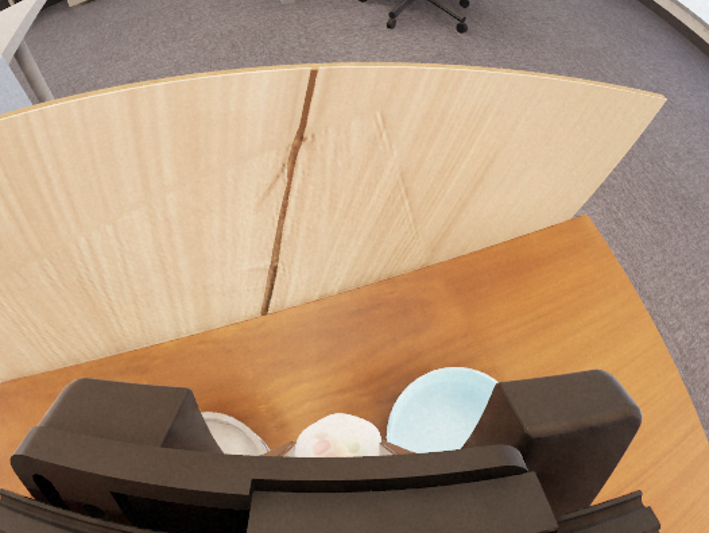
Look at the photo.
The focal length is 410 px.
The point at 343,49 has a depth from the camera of 165.3 cm.
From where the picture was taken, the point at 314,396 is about 23.6 cm away.
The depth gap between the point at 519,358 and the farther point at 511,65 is 140.7 cm.
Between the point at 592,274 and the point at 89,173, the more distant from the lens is the point at 592,274.
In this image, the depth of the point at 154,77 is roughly 155.3 cm.
